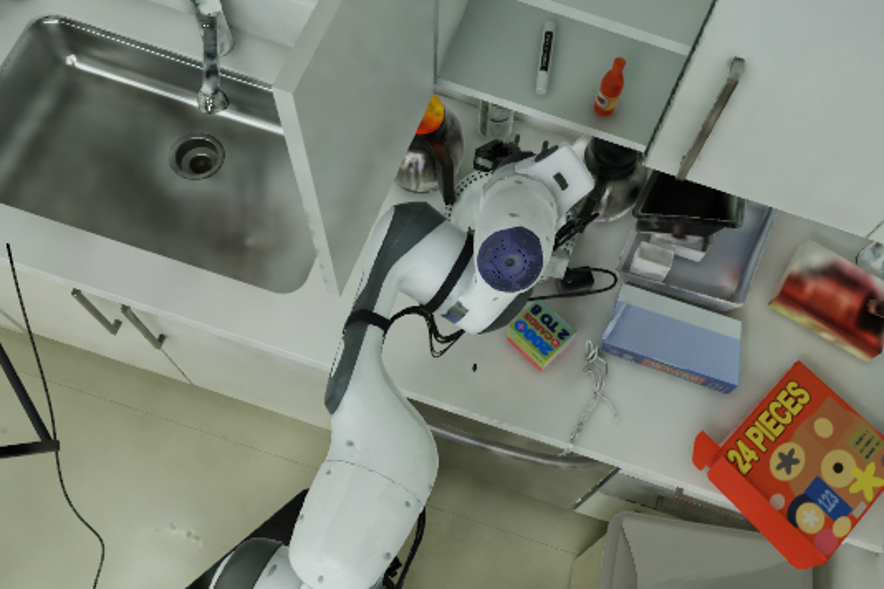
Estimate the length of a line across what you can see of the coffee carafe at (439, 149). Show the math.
Real size ~ 16.5 cm
Opposite edges: (424, 193), (452, 112)
Size in pixels = sqrt((452 - 424)**2 + (193 - 112)**2) = 86 px
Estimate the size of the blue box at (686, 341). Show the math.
Real size ~ 25.3 cm
Opposite edges: (609, 316), (739, 359)
Size in pixels = sqrt((739 - 609)**2 + (359 - 316)**2) = 137 px
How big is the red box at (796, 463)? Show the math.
Real size ~ 26.7 cm
Opposite edges: (744, 416), (858, 519)
Size in pixels = sqrt((858 - 744)**2 + (519 - 416)**2) = 154 px
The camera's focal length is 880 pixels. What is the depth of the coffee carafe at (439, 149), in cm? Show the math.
Distance from the camera = focal length * real size / size in pixels = 880 * 16.5 / 86 = 168.8 cm
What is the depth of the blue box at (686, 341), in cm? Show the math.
Distance from the camera = focal length * real size / size in pixels = 880 * 25.3 / 137 = 162.5 cm
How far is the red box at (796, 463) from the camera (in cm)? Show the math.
Distance from the camera = focal length * real size / size in pixels = 880 * 26.7 / 154 = 152.6 cm
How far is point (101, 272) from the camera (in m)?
1.624
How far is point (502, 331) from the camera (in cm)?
167.3
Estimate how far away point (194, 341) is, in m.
1.882
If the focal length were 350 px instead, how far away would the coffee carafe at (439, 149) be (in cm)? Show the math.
Distance from the camera = focal length * real size / size in pixels = 350 * 16.5 / 86 = 67.2 cm
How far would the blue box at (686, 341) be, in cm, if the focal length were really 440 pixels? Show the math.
Distance from the camera = focal length * real size / size in pixels = 440 * 25.3 / 137 = 81.3 cm
